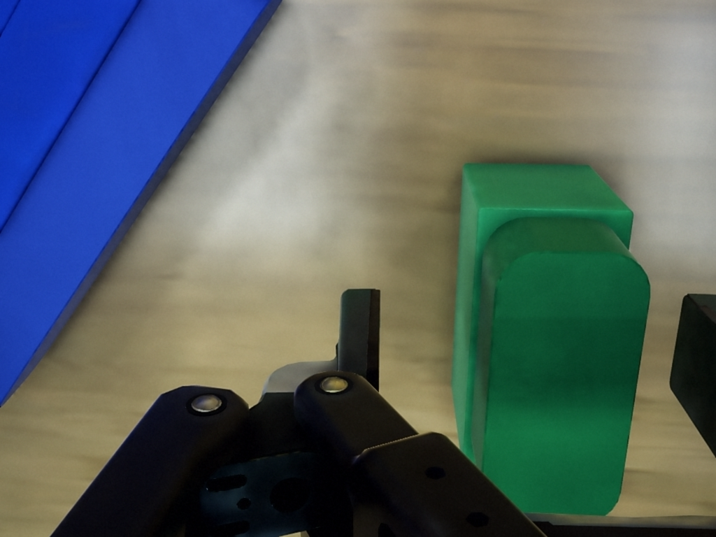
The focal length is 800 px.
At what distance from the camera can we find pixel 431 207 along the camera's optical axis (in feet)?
0.659

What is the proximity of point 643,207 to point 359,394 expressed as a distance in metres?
0.114

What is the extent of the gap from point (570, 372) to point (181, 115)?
0.093 metres

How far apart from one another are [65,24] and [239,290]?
81 mm

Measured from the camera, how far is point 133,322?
8.52 inches

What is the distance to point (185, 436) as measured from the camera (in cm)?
10.6

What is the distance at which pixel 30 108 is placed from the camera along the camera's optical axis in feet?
0.538

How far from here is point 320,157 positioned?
0.198 m

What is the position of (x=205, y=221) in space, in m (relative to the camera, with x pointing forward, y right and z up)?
(0.205, -0.039, 0.012)

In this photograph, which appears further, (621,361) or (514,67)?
(514,67)

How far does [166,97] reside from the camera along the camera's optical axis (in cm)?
16.3

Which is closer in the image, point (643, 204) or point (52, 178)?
point (52, 178)

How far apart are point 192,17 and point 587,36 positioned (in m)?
0.090

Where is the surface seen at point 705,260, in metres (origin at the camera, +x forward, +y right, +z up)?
(0.203, 0.088, 0.002)

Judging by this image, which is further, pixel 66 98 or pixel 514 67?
pixel 514 67

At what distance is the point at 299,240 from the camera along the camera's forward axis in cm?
20.6

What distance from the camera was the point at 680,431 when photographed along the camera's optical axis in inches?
8.72
